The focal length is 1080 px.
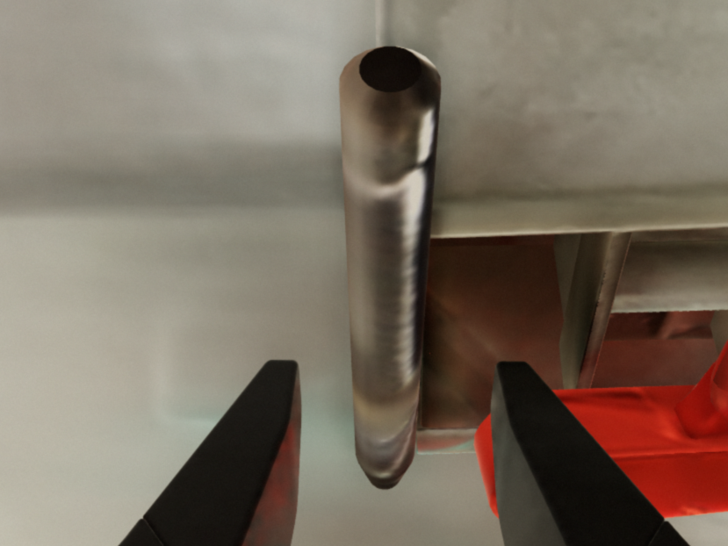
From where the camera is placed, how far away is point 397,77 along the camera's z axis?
103 millimetres

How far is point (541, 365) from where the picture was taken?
0.607ft

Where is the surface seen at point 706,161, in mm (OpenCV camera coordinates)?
(41, -13, 131)

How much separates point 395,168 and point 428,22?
26 millimetres

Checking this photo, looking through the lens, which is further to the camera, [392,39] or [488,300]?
[488,300]

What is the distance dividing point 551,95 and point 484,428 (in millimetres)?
56

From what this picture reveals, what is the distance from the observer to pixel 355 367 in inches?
5.89

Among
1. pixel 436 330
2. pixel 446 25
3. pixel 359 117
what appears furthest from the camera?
pixel 436 330

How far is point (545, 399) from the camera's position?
0.127 meters

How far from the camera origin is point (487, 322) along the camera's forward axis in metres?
0.190

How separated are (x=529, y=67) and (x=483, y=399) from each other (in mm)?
71

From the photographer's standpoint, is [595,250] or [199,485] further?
[595,250]

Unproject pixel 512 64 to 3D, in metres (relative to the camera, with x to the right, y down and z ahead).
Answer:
(0.017, -0.025, 0.127)

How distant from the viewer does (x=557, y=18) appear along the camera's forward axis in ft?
0.413

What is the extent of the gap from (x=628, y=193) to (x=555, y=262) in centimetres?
6.7

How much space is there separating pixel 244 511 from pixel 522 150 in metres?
0.055

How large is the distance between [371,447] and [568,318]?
1.52 inches

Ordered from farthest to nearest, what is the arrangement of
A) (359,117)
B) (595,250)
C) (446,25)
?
(595,250), (446,25), (359,117)

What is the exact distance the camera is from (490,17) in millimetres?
126

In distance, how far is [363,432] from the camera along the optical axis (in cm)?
16.5

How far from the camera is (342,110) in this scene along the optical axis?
0.106m

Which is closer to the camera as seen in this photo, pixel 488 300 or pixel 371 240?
pixel 371 240

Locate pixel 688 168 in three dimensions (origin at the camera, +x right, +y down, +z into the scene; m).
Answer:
(0.039, -0.013, 0.131)
